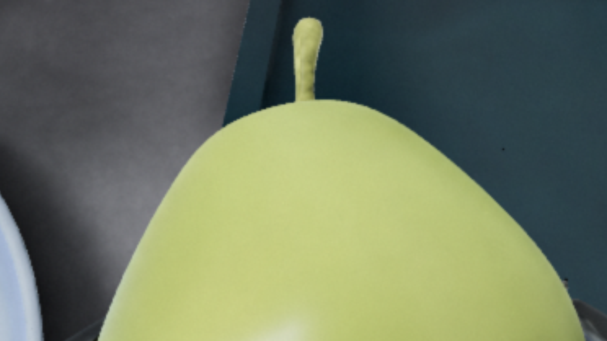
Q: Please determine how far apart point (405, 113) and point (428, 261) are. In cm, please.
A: 16.4 centimeters
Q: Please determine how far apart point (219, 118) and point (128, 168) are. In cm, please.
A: 3.3 centimeters
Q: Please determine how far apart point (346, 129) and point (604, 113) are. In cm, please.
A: 17.3 centimeters
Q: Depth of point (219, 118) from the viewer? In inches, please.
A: 10.3 inches
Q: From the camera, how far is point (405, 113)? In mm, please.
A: 256 millimeters
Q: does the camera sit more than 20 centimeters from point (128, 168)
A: Yep
